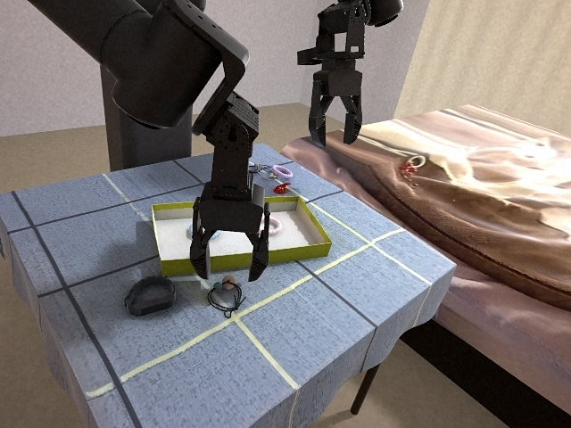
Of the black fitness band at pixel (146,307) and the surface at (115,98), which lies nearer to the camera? surface at (115,98)
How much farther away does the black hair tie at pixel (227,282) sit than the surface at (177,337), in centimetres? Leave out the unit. 7.7
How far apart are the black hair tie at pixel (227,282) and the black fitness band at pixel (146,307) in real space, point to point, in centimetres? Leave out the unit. 11.7
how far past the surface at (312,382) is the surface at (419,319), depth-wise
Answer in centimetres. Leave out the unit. 22.9
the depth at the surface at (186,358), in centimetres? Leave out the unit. 46.6
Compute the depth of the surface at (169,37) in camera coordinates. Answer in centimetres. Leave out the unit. 35.7
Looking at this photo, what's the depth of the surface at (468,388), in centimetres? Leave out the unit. 109.0
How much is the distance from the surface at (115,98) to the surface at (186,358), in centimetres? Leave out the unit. 31.0
